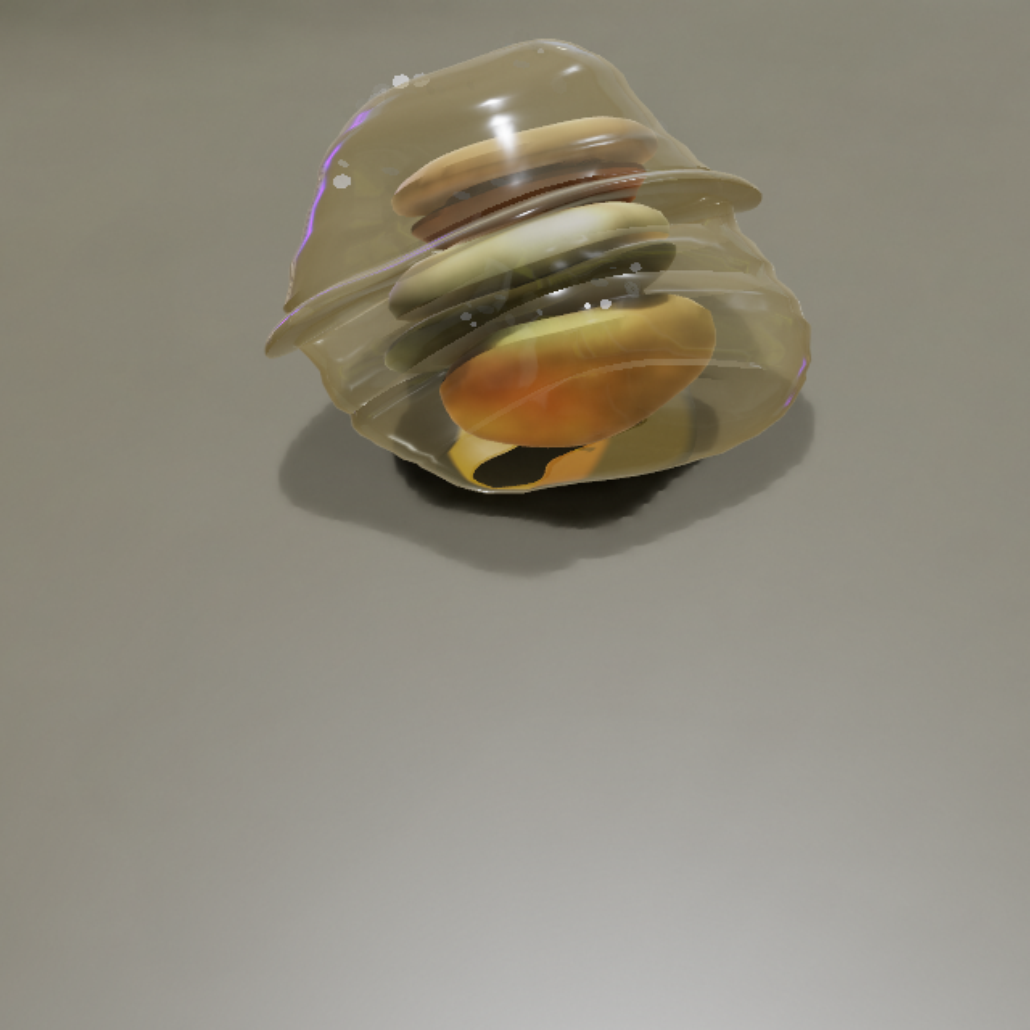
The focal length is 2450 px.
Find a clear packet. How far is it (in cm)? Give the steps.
Position in the image: (441, 280)
Edge pixels: (342, 130), (728, 450)
Size in the image = √((728 - 342)² + (450 - 130)²) = 501 px
Physical size ≈ 4.5 cm
Distance from the camera = focal length × physical size / size in the image = 2450 × 4.5 / 501 = 22.0 cm
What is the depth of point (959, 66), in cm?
27.0
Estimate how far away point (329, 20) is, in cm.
28.1
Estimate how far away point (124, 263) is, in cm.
25.2
